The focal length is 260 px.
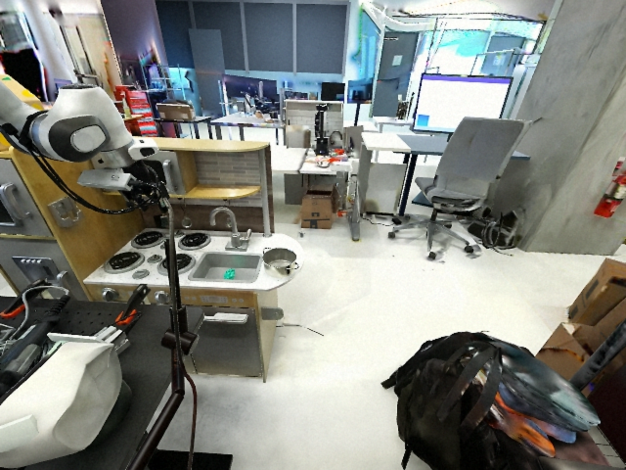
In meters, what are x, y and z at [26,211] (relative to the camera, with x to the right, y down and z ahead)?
(-0.856, -0.069, 0.786)

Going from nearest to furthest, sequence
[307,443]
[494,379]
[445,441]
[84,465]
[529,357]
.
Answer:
[84,465] → [494,379] → [529,357] → [445,441] → [307,443]

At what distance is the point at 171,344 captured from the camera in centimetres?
40.7

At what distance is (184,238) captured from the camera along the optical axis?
45.91 inches

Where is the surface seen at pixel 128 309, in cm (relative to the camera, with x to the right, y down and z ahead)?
(-42.6, 17.3, 60.6)

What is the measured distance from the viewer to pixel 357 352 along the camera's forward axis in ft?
4.447

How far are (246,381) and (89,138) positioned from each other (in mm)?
1109

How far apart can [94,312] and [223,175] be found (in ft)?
2.141

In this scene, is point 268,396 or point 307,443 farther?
point 268,396

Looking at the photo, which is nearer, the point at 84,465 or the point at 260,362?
the point at 84,465

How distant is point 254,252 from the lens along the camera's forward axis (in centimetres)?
111.5

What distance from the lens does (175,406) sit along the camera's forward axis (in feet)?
1.038

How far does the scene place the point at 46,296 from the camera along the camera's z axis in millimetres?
675

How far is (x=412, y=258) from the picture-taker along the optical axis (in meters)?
2.091

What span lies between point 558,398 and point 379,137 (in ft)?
6.854

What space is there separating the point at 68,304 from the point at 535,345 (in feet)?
6.652

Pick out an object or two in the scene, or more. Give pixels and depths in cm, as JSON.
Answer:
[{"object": "bag", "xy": [430, 409], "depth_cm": 82.5}, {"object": "desk chair", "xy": [467, 144], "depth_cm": 186.3}, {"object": "big carton", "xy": [314, 211], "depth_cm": 235.8}]

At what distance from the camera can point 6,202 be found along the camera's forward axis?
0.733 meters
